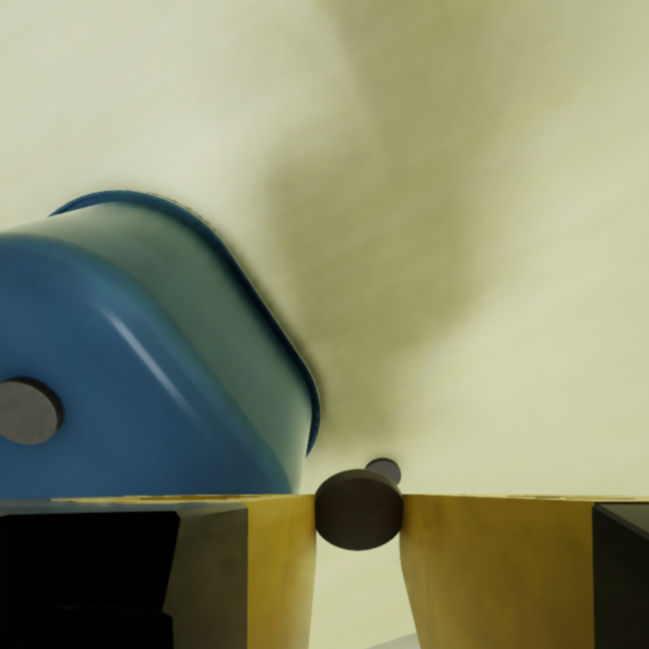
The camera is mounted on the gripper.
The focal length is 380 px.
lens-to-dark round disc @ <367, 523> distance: 0.078 metres
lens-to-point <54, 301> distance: 0.096 metres
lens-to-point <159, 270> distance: 0.115 metres
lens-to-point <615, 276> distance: 0.164 metres
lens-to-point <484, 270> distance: 0.165 metres
